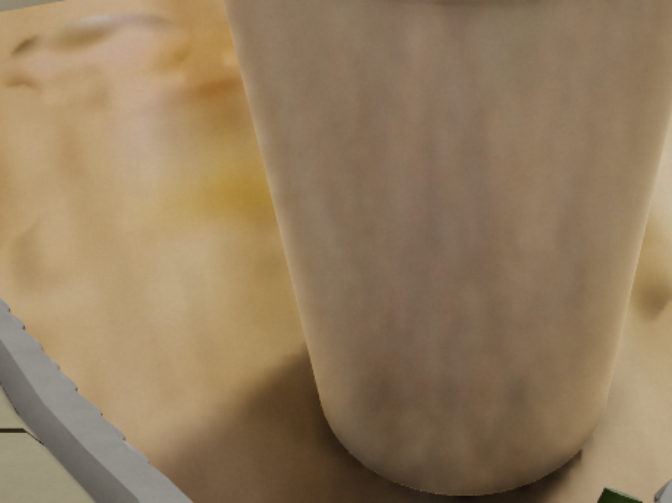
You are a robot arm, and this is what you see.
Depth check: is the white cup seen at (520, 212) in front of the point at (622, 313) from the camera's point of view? Yes
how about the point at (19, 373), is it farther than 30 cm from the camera No
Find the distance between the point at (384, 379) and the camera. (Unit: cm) Roughly 33.4 cm
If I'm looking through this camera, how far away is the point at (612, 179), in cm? Roughly 29.5 cm
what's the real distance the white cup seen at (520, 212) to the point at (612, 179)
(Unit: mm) Roughly 18 mm
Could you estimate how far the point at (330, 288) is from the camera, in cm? Roughly 32.2 cm
